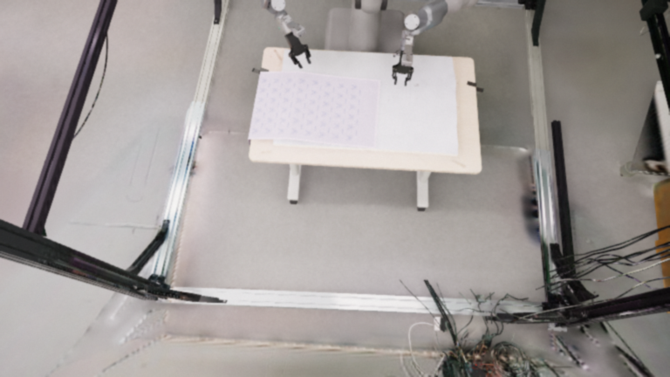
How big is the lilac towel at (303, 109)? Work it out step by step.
True span ≈ 56.0 cm
Edge pixels: (253, 109), (378, 110)
Apparent span = sqrt((378 - 253)^2 + (110 - 109)^2) = 125 px
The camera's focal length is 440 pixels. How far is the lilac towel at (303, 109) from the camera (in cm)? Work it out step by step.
Distance = focal length * true span / apparent span = 440 * 56.0 / 125 = 197.1 cm
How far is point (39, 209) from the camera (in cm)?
136.7
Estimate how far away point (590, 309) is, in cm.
191.8
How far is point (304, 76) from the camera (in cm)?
198.9
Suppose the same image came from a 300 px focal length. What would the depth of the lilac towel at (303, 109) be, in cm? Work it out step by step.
Distance = focal length * true span / apparent span = 300 * 56.0 / 125 = 134.4 cm
